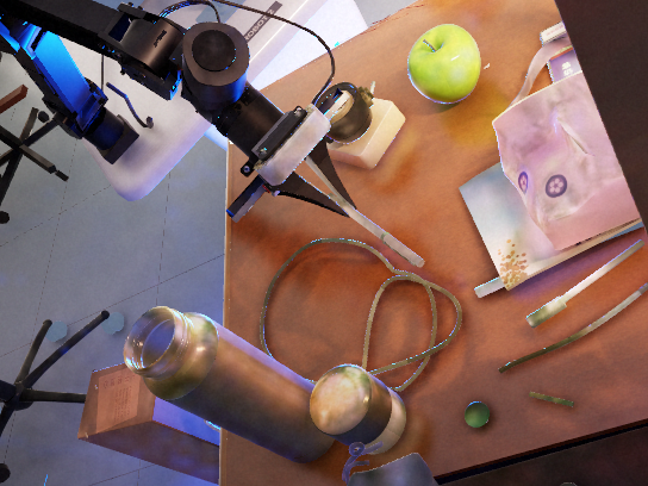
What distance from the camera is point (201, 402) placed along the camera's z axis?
1.692 feet

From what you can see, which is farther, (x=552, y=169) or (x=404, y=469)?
(x=552, y=169)

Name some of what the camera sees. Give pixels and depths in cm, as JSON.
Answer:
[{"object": "green apple", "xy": [437, 64], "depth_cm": 70.9}, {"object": "lanyard", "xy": [535, 62], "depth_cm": 70.8}, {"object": "brown thermos bottle", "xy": [280, 413], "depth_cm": 56.7}, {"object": "thin strip", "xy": [597, 323], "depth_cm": 54.1}]

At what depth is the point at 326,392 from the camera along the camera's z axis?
1.880 ft

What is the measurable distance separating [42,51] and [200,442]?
20.56 inches

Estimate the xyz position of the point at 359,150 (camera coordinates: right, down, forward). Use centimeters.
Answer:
(4.0, -10.4, 76.8)

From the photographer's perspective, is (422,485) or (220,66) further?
(220,66)

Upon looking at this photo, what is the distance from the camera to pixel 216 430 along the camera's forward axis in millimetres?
784

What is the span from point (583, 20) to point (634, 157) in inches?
3.63

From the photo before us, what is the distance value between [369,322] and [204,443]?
274 millimetres

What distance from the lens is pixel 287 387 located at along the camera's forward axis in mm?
574

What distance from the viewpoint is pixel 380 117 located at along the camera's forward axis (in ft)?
2.54

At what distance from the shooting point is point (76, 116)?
3.382 feet

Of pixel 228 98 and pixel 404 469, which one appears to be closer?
pixel 404 469

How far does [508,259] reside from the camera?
60.3 cm

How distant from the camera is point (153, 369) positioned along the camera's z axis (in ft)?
1.61

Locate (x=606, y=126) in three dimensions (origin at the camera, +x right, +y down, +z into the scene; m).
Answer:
(0.130, -0.053, 0.312)

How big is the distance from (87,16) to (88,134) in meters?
0.45
